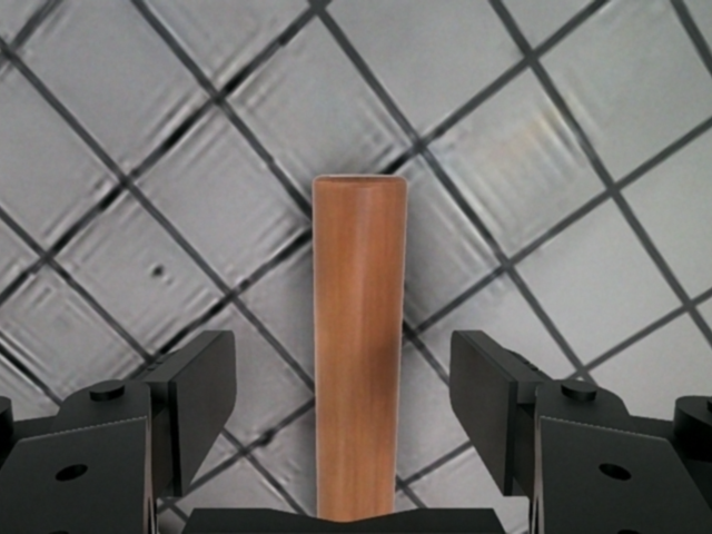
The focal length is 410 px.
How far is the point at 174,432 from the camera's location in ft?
0.237

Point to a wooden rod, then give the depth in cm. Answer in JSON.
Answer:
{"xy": [352, 268], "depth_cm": 10.5}

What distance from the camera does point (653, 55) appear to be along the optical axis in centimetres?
11.8

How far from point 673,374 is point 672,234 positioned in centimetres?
4.9

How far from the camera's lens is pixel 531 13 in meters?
0.114

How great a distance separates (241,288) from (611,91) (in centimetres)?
12.6

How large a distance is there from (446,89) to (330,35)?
0.119ft

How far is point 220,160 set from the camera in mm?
123

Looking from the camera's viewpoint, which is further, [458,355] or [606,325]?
[606,325]

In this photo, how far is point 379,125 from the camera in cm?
12.1

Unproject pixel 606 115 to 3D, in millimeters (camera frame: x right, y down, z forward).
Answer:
(73, -44, 121)

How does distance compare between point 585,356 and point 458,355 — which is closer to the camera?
point 458,355

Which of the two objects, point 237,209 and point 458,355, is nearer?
point 458,355

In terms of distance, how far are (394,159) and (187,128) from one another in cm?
6.3

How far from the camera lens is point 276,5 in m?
0.113

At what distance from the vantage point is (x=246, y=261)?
13.1cm

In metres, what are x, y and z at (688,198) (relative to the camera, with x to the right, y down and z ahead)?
(0.101, -0.021, 0.128)

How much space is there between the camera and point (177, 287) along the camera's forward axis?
0.133 meters
